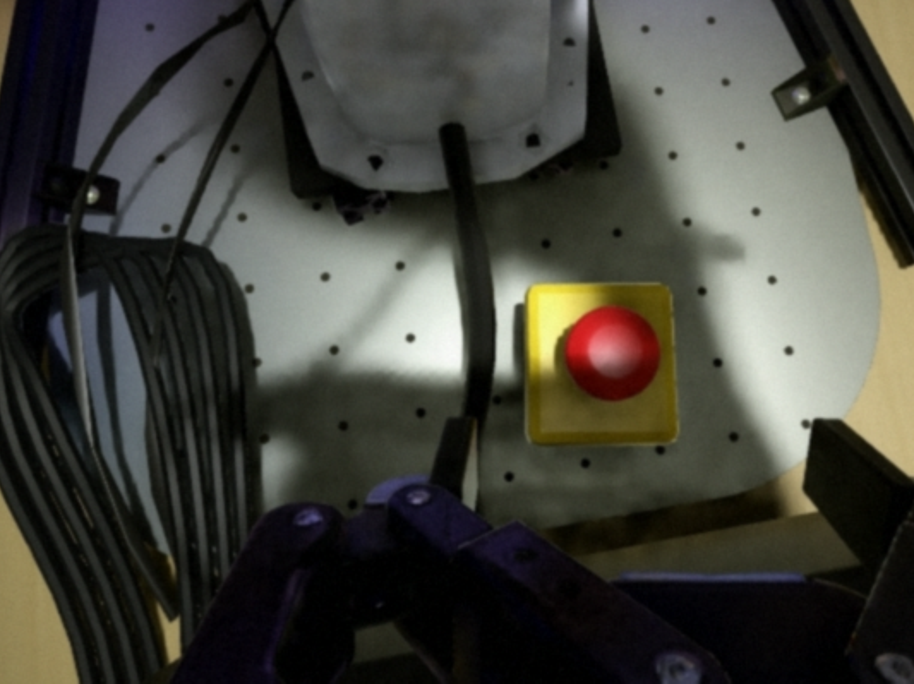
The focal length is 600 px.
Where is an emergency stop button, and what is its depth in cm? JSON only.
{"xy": [609, 378], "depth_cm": 22.8}
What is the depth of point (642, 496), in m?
0.312
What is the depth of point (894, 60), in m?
0.366
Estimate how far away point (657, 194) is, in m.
0.339
